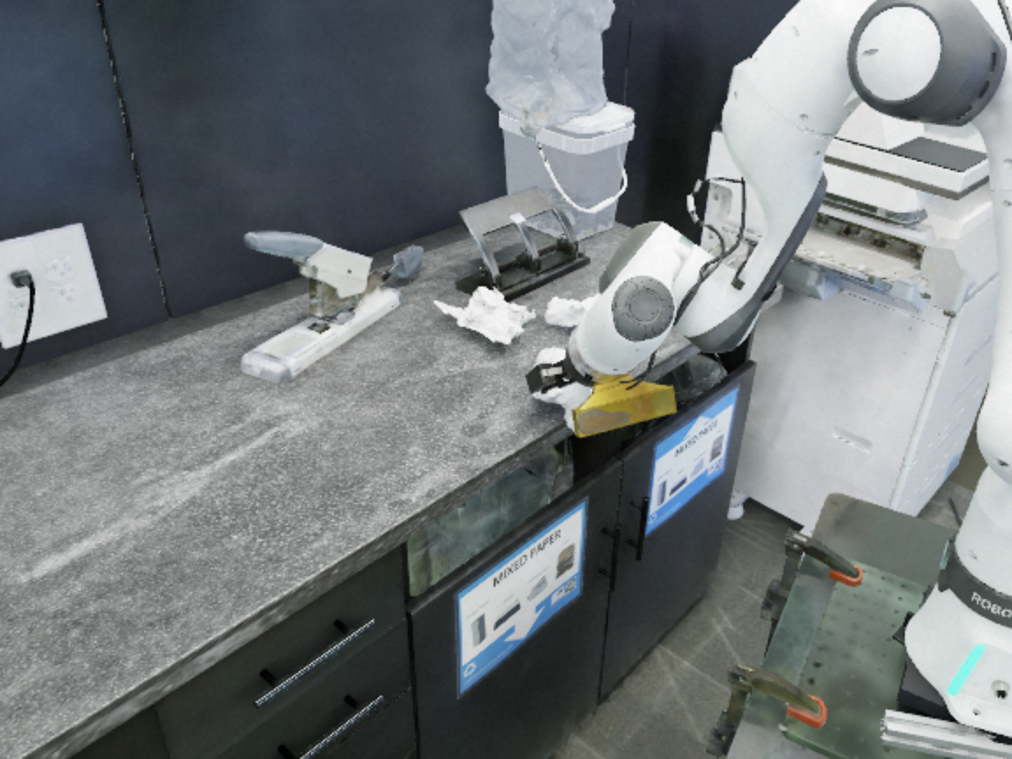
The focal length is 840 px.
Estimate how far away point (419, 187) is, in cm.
164.0
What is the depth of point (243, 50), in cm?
126.4
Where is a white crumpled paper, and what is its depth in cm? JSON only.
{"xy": [499, 315], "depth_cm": 135.7}
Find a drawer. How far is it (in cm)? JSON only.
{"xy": [285, 740], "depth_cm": 101.0}
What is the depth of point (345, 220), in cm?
153.2
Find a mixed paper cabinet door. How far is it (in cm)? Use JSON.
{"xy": [492, 629], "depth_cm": 129.3}
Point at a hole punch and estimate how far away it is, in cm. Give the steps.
Position in the image: (513, 273)
Edge pixels: (489, 202), (531, 291)
Apparent size = √((531 - 489)² + (291 - 202)²) = 98 px
Real size ≈ 17.8 cm
Depth = focal length × real size / apparent size = 840 × 17.8 / 98 = 152.6 cm
